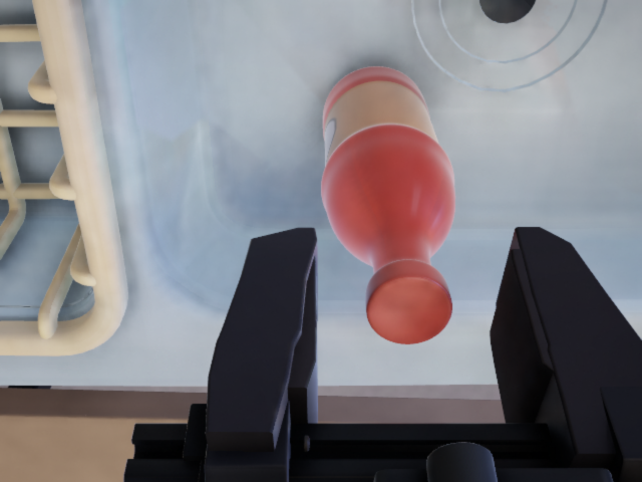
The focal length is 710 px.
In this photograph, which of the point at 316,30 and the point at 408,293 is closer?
the point at 408,293

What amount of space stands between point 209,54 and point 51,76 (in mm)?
69

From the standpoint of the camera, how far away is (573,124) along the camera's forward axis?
235 millimetres

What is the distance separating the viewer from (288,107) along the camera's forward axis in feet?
0.761

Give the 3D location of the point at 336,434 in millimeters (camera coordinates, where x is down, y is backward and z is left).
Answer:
(31, -113, -2)

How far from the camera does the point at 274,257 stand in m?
0.129

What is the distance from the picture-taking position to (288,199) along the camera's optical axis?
24.9 centimetres

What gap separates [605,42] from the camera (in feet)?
0.725

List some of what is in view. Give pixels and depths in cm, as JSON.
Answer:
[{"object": "yellow dish rack", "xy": [76, 83], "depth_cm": 16.2}]

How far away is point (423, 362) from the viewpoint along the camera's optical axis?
21.5 centimetres

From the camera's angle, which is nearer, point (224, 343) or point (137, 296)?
point (224, 343)

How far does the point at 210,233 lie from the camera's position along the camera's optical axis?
23.4cm

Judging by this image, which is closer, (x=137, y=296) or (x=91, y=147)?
(x=91, y=147)

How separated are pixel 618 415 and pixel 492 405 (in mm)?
304

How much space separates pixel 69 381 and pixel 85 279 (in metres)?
0.046

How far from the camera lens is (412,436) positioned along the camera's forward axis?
4.45 inches

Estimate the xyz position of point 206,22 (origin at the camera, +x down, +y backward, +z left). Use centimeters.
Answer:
(-6.6, -21.6, 3.5)

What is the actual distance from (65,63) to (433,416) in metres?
0.291
